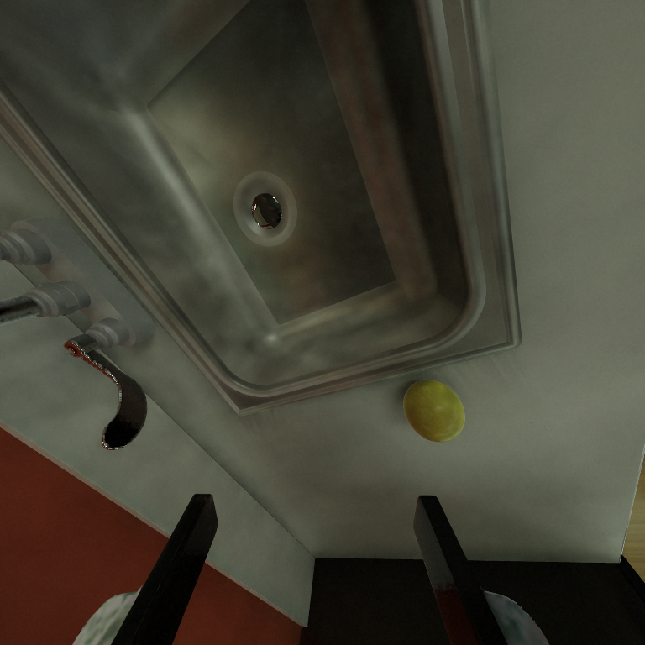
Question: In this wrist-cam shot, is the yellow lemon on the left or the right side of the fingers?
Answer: right

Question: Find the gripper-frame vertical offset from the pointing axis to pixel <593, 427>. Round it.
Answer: down: 0.09 meters

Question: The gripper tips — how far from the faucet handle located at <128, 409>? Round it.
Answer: 0.23 meters

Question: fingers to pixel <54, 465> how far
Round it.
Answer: 0.34 meters

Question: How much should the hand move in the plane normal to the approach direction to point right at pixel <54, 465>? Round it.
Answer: left: 0.30 meters / down: 0.13 meters

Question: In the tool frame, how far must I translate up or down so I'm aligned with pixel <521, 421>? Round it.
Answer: down: 0.09 meters

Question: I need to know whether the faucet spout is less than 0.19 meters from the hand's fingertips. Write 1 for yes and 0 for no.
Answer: 0

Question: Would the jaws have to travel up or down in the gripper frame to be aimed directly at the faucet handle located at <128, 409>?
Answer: down

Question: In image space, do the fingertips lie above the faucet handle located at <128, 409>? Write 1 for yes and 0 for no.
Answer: 0

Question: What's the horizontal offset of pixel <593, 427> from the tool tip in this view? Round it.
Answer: right: 0.32 meters

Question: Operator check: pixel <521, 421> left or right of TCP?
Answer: right

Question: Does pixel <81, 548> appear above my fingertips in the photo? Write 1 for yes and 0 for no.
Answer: 0

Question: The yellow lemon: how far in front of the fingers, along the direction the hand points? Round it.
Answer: 0.09 meters

